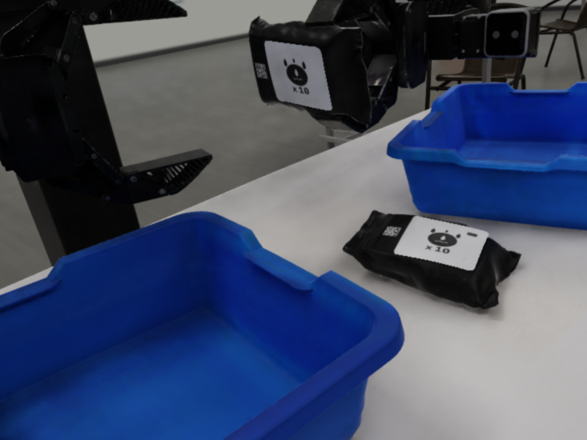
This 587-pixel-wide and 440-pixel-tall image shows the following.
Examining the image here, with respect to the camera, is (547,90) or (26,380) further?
(547,90)

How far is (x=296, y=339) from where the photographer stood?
32.5 cm

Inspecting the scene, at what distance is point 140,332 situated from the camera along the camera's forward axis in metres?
0.398

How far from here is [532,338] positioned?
0.341 metres

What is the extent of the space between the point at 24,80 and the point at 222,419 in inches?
9.71

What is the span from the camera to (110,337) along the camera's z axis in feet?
1.268

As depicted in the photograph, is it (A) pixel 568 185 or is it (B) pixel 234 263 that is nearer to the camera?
(B) pixel 234 263

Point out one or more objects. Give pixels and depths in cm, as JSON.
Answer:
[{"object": "blue bin", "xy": [573, 174], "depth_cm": 43.4}]

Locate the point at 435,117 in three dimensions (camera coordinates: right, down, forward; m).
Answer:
(0.178, -0.128, 0.630)

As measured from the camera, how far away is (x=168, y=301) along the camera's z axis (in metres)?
0.407

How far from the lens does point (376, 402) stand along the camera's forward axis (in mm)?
308

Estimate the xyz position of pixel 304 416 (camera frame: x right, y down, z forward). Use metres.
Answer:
(0.005, 0.083, 0.210)

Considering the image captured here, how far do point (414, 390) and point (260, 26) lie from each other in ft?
1.035

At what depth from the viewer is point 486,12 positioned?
63.9cm

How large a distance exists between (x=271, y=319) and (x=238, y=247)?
6.0 cm

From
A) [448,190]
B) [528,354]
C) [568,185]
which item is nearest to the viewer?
[528,354]

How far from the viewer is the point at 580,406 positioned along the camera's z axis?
0.284 metres

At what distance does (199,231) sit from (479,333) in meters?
0.227
